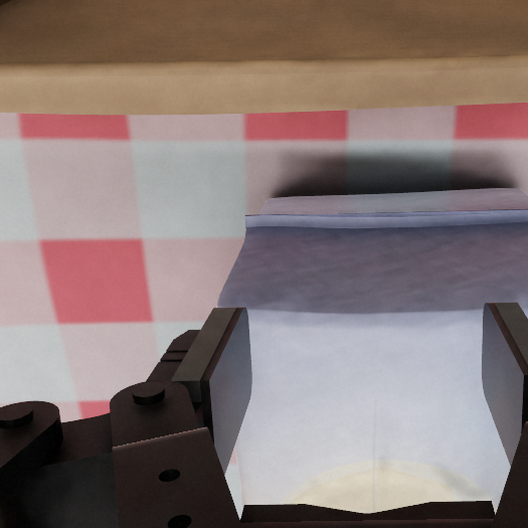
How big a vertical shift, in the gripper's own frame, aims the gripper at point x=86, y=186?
11 millimetres up

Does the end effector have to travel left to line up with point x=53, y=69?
yes

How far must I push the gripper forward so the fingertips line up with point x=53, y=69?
~13 millimetres

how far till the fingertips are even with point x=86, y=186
~125 millimetres

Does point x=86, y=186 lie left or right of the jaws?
left

